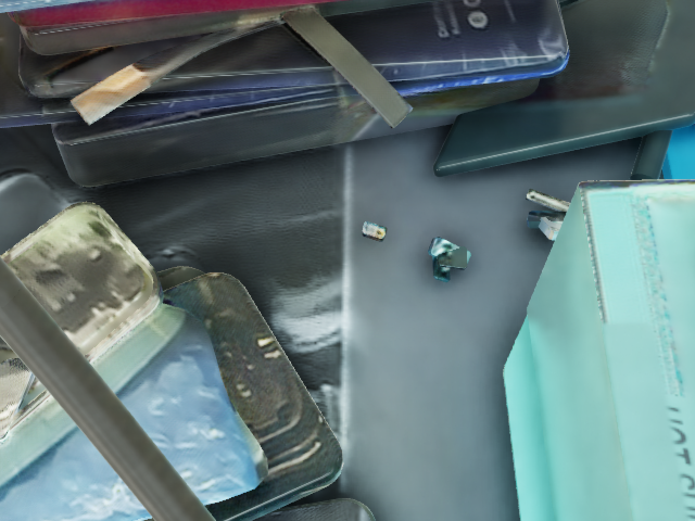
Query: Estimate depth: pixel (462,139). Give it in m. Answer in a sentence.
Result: That's 0.394 meters.
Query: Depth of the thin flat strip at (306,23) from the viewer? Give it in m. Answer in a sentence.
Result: The thin flat strip at (306,23) sits about 0.360 meters away.
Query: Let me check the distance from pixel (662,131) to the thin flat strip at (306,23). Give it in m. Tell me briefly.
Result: Roughly 0.121 meters in a straight line.
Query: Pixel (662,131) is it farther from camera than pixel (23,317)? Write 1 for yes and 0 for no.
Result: 1
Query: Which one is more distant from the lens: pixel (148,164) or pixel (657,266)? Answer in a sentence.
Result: Pixel (148,164) is further.
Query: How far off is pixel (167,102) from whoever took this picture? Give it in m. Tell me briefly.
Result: 0.366 meters.
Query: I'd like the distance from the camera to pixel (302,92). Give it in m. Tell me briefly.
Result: Around 0.369 meters.
